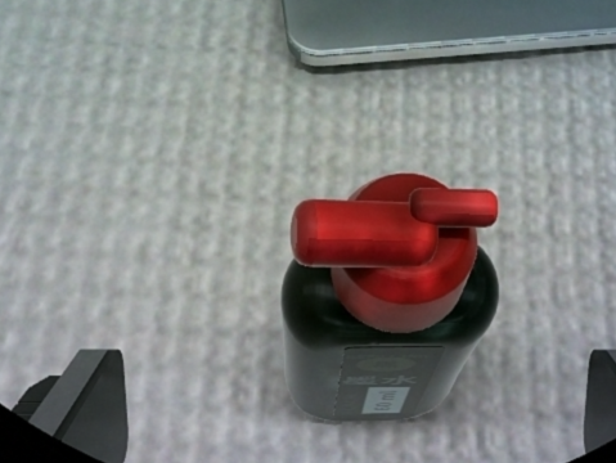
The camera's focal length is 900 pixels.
Estimate the distance from the camera to the spot at pixel (416, 17).
30.8 cm
Quick one: depth of the spot at pixel (95, 180)?
29.5 cm
The spot at pixel (585, 423) is how far from the camera?
16.4 cm
How much greater is the camera distance to the spot at pixel (37, 169) than to the spot at pixel (301, 257)?
13.4 cm
I'd like the distance from the camera to the spot at pixel (565, 126).
30.6 cm
